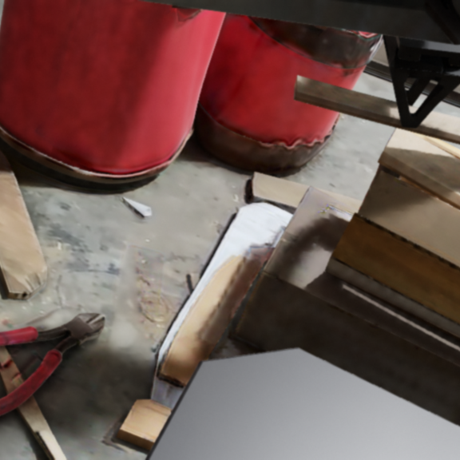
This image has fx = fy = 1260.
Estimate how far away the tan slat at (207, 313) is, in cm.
129.0
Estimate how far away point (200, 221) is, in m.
1.447
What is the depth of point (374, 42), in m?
1.481
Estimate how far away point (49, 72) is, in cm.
132.8
